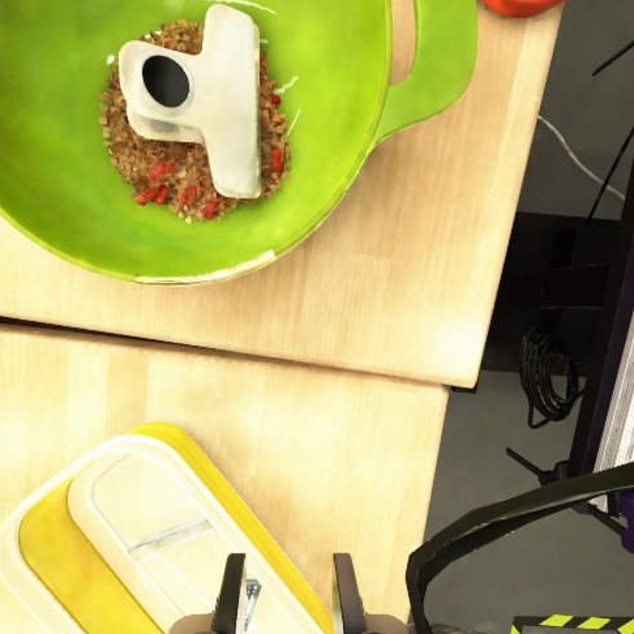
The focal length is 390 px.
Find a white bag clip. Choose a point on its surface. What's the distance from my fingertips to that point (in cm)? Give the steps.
Where the fingertips would meet: pixel (289, 576), depth: about 14.6 cm
White bag clip: pixel (208, 105), depth: about 19.6 cm
Forward = object depth - fingertip depth = 19.6 - 14.6 = 5.0 cm
Right of the fingertips: about -4.0 cm
Down from the fingertips: about -20.8 cm
Straight-line distance = sqrt(forward^2 + right^2 + down^2) = sqrt(5.0^2 + (-4.0)^2 + (-20.8)^2) = 21.8 cm
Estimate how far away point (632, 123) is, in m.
1.172
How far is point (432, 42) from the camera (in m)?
0.159
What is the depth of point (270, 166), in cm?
23.1
